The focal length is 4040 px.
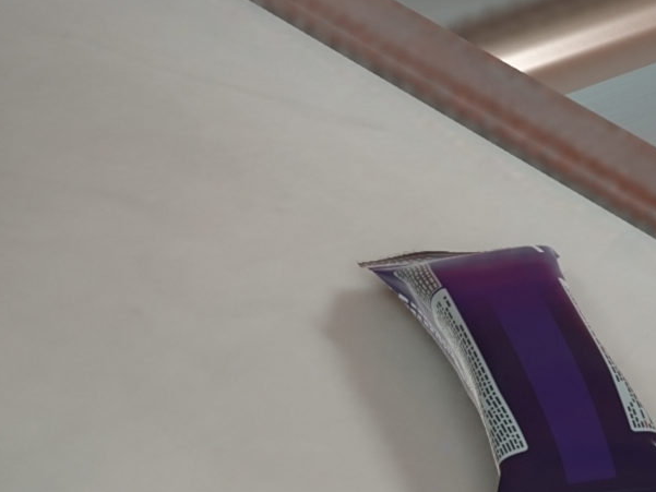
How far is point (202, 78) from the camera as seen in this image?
114.0 centimetres

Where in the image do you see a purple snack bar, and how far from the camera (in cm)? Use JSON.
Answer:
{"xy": [513, 347], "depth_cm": 94.9}

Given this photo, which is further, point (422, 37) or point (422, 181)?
point (422, 37)

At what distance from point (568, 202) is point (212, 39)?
14.1 cm

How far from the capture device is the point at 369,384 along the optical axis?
99.0 centimetres

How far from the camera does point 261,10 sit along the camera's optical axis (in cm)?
117.8

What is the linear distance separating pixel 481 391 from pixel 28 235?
0.560 feet

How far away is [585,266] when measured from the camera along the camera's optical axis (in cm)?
104.0

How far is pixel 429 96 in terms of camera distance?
1122 millimetres

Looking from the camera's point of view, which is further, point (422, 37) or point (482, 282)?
point (422, 37)

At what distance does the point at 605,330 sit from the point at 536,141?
101 millimetres

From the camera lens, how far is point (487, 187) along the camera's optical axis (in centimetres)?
107.9

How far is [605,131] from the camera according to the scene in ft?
3.611

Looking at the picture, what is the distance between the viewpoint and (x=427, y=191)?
1078mm

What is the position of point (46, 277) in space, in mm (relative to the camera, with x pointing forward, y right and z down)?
(1040, -73, 8)

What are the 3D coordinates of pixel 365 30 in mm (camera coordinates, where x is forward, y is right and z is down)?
(1159, 11, -62)

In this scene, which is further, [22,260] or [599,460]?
[22,260]
